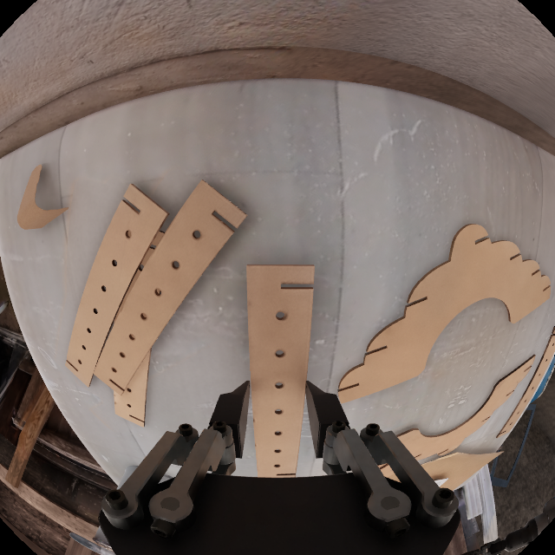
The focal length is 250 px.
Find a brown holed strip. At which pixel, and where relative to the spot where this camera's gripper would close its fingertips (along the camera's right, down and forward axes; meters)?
[270, 370], offset (-0.005, -0.012, -0.007)

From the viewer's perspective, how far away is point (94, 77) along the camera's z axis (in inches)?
14.47

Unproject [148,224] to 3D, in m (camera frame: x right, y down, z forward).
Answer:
(-0.079, -0.033, 0.139)

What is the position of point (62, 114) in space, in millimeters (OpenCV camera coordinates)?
(-721, -547, 496)

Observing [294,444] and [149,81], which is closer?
[294,444]

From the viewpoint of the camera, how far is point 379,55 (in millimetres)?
362

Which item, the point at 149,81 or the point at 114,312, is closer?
the point at 114,312

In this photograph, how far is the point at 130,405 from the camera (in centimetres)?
19.6

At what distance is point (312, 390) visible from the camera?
0.12 metres

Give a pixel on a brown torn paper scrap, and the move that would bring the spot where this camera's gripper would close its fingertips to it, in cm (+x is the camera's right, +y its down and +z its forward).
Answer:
(28, 207), offset (-18.1, -11.8, -3.6)

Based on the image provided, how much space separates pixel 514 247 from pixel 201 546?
25.6cm

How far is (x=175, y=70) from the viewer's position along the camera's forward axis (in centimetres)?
44.6

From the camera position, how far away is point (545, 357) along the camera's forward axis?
7.20 inches

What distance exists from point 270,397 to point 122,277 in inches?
4.99

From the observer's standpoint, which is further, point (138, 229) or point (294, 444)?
point (294, 444)

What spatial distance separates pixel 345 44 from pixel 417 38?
0.491ft

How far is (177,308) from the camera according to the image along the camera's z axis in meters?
0.16

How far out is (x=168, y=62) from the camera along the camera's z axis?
1.316 feet

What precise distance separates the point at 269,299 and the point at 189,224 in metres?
0.06
